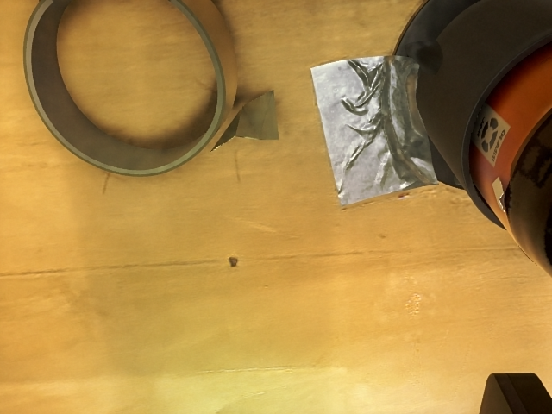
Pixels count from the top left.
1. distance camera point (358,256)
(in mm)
approximately 292 mm
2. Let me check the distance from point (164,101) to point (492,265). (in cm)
approximately 18.7 cm
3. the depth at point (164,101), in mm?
approximately 252 mm
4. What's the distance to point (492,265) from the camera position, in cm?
approximately 29.5 cm
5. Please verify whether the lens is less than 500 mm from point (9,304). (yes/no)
yes
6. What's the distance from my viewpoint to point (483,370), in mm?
approximately 331 mm
